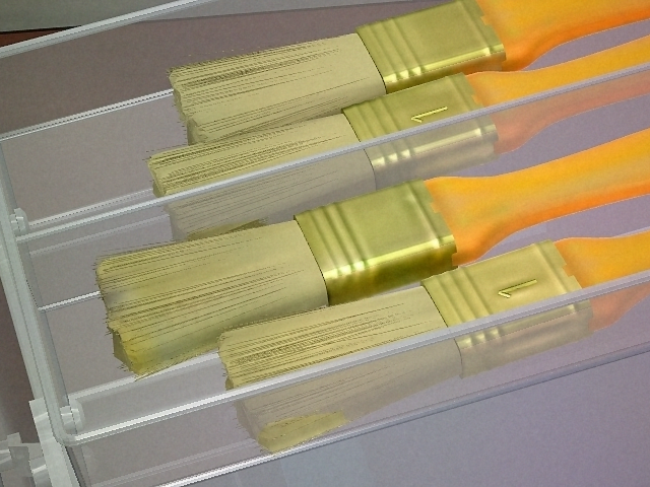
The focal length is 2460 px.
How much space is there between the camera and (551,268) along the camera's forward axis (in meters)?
0.464

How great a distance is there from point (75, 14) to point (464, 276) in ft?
0.910

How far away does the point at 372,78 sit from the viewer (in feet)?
1.675

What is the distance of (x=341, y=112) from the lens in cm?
50.5

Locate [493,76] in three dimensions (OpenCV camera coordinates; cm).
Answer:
(3.5, -3.4, 50.7)

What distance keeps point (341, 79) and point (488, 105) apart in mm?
32

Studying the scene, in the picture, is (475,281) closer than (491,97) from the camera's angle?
Yes

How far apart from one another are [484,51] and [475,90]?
0.013 metres

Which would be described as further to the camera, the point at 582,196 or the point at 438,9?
the point at 438,9

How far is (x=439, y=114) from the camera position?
19.67 inches

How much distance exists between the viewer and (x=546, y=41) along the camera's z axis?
0.518 m

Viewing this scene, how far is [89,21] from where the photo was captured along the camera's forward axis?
71.5cm

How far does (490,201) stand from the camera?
0.481 m

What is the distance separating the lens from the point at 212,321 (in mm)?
465

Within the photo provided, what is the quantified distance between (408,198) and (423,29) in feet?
0.169

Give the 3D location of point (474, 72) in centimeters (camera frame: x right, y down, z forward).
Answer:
(3.1, -3.6, 51.4)

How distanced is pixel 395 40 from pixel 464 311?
82mm

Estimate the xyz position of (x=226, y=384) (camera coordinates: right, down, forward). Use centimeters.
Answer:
(-1.8, 2.6, 46.2)

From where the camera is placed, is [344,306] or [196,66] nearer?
[344,306]

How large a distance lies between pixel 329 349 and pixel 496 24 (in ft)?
0.322

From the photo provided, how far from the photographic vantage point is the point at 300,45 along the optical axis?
0.520 metres
